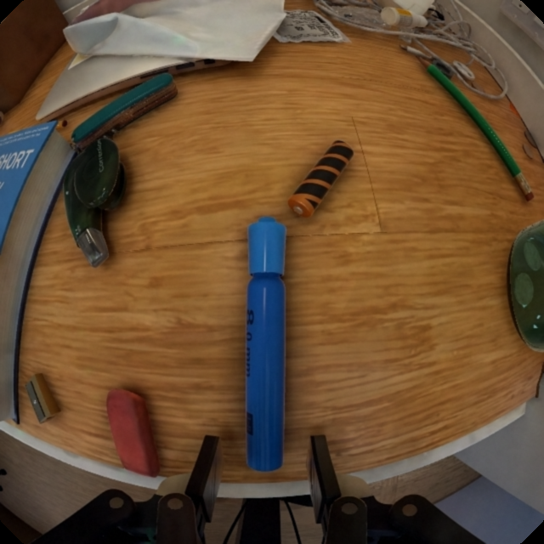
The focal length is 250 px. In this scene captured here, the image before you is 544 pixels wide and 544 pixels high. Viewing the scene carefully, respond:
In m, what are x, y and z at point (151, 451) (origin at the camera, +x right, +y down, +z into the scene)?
(-0.065, 0.097, 0.102)

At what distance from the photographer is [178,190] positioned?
0.14 m

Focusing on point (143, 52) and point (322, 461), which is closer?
point (322, 461)

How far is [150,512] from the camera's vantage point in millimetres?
49

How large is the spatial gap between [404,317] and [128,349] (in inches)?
5.93

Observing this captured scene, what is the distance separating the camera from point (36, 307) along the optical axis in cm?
12.4

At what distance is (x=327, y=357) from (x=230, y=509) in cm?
110.0

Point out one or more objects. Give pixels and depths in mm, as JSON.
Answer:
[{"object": "pink eraser", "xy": [125, 419], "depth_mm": 100}, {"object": "small glue bottle", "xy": [399, 18], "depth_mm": 142}, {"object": "silver laptop", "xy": [63, 98], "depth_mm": 143}, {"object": "teal pocket knife", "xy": [132, 100], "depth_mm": 130}, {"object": "blue marker", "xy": [263, 376], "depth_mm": 100}, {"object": "green correction tape", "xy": [92, 172], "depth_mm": 117}]

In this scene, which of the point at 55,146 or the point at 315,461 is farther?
the point at 55,146

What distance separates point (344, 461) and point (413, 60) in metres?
0.34

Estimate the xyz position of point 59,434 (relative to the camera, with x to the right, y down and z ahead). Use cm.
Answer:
(-15.0, 11.5, 10.7)

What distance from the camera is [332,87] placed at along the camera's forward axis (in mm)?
153

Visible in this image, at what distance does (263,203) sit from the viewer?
13.4 cm

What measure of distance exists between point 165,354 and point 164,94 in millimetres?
175

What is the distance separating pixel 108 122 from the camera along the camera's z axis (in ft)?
0.43

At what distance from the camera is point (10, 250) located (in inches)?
4.20

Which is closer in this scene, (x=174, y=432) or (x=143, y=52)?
(x=174, y=432)

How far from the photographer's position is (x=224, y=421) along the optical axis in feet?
0.37
